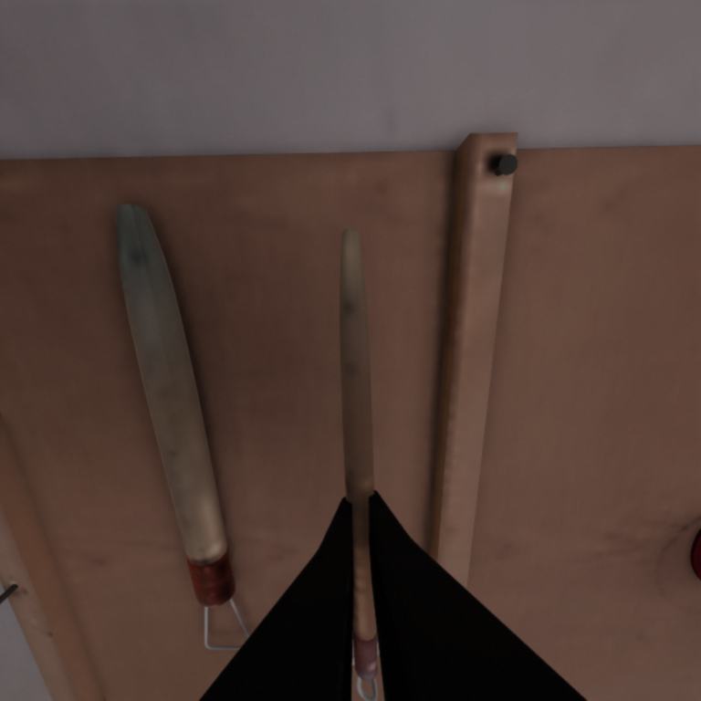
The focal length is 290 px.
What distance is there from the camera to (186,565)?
192mm

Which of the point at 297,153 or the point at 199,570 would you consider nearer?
the point at 297,153

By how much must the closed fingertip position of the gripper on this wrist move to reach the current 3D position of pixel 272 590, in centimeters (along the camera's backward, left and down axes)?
(-9.5, 5.8, 10.9)

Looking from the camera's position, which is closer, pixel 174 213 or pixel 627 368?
pixel 174 213

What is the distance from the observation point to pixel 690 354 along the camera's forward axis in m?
0.157

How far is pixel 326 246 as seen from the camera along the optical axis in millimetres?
141

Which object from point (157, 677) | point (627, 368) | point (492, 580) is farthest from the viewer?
point (157, 677)

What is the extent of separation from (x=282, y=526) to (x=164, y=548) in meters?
0.080

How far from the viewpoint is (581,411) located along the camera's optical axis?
16.5 centimetres

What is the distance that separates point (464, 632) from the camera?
0.138 feet

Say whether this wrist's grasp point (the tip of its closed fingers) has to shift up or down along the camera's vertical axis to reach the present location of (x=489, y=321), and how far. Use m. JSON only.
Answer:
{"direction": "up", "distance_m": 0.071}

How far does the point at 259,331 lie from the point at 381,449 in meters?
0.098

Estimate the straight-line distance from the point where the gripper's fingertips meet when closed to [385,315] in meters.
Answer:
0.090

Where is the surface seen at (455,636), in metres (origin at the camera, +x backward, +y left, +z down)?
(-0.041, -0.015, 0.042)

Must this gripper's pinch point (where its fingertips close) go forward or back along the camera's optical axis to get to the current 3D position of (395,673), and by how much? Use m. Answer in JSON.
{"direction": "back", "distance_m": 0.036}

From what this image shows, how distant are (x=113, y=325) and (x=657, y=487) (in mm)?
334

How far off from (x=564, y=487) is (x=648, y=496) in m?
0.055

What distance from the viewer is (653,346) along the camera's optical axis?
15.5 cm

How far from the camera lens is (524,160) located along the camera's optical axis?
0.434 feet

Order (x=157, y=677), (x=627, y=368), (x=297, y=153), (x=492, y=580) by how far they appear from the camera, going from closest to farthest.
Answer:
(x=297, y=153) → (x=627, y=368) → (x=492, y=580) → (x=157, y=677)

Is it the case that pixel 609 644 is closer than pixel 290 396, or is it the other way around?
pixel 290 396

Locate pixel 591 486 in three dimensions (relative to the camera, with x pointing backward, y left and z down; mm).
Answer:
(-178, -150, 85)

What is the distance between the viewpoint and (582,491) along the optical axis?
17.9cm

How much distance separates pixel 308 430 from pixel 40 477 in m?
0.168

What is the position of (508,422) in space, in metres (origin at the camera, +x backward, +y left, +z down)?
(-0.166, -0.093, 0.042)

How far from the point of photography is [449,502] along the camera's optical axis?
0.163 metres

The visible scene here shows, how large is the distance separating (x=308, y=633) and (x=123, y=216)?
0.159 m
